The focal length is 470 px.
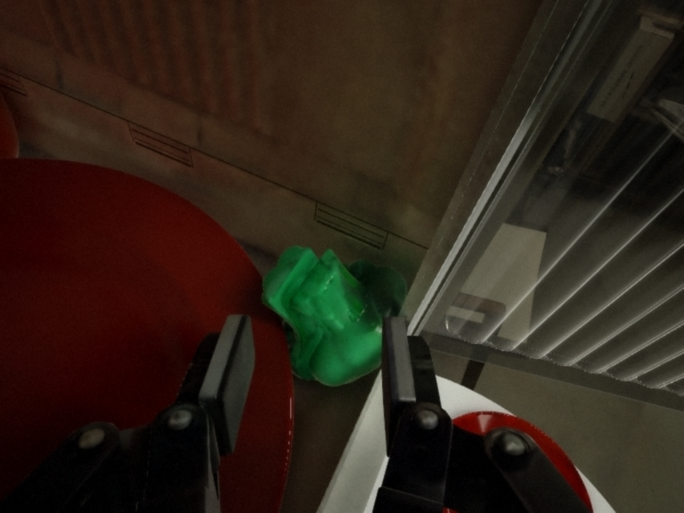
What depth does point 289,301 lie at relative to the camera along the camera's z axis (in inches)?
7.16

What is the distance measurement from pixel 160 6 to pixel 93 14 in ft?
0.124

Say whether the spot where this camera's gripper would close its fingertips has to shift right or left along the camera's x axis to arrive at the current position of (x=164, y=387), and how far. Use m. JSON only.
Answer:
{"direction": "left", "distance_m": 0.069}

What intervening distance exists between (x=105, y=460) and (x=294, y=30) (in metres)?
0.136

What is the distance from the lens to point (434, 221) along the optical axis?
0.610 ft

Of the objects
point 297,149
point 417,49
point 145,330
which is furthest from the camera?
point 145,330

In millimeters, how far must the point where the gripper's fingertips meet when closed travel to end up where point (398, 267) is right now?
74

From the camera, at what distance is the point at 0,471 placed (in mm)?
182

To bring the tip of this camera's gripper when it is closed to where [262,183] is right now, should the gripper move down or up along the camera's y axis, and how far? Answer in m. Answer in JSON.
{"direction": "up", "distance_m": 0.060}

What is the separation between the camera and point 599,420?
1.575 metres

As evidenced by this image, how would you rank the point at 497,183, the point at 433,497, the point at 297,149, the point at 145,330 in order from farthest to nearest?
the point at 145,330, the point at 297,149, the point at 497,183, the point at 433,497

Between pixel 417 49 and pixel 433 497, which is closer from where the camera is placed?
pixel 433 497

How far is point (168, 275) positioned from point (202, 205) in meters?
0.045

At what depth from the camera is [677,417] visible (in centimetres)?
161.3

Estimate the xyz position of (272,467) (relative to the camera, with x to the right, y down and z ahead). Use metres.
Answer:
(-0.025, 0.075, 0.169)

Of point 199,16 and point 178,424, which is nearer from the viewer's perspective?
point 178,424

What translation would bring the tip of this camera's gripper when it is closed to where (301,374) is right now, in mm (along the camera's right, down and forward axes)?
(-8, 23, 42)

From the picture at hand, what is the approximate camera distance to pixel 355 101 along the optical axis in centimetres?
16.9

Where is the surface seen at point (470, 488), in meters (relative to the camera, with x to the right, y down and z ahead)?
(0.028, 0.051, 0.104)

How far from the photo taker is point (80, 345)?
214 millimetres

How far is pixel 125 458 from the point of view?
10.7 centimetres

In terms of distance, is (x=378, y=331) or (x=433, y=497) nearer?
(x=433, y=497)

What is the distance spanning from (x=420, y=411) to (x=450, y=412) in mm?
714

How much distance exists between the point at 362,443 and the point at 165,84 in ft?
0.542

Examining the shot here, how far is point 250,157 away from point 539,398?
1.641 metres

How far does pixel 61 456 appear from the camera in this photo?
0.100m

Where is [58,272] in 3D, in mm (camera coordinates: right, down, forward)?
(-140, 8, 234)
